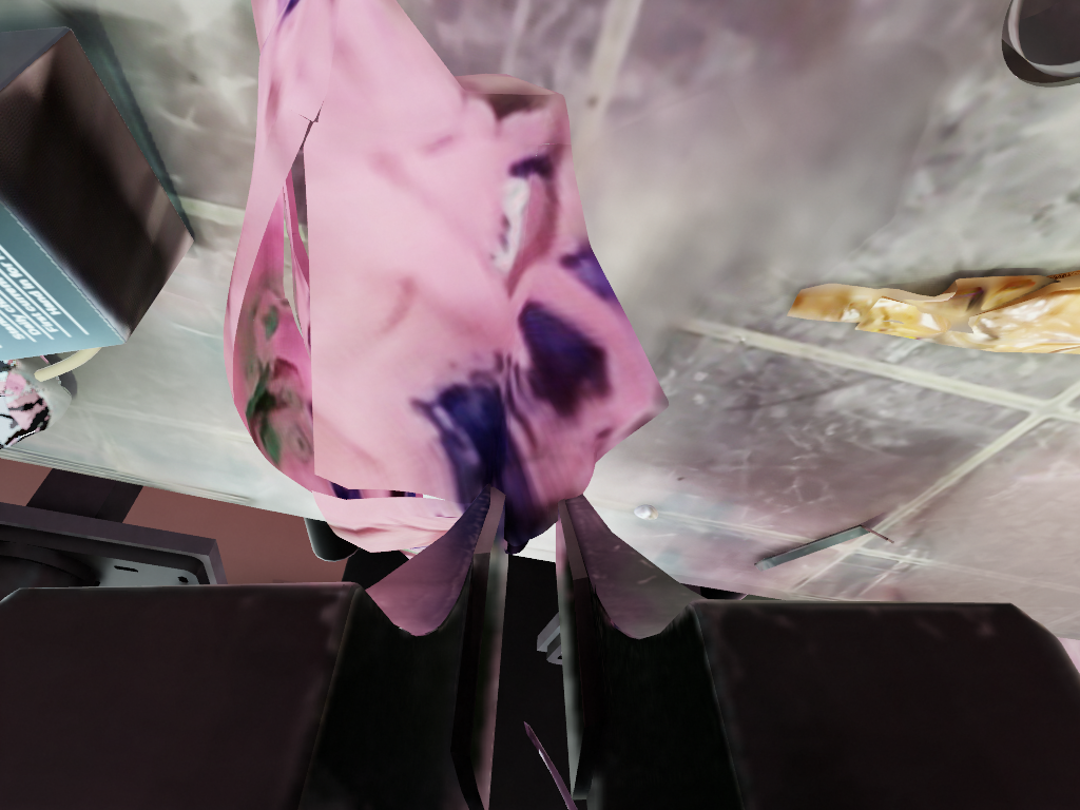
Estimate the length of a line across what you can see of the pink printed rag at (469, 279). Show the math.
Actual span ≈ 8.5 cm
Edge pixels: (231, 279), (607, 279)
Span in pixels = 607 - 231 = 376 px
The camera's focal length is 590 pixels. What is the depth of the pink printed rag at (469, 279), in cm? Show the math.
Distance from the camera = focal length * actual span / span in pixels = 590 * 8.5 / 376 = 13.3 cm
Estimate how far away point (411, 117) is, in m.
0.116
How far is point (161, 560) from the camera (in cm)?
38.6
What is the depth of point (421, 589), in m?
0.082
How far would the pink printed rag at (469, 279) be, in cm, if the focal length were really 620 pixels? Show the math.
Distance from the camera = focal length * actual span / span in pixels = 620 * 8.5 / 376 = 14.0 cm
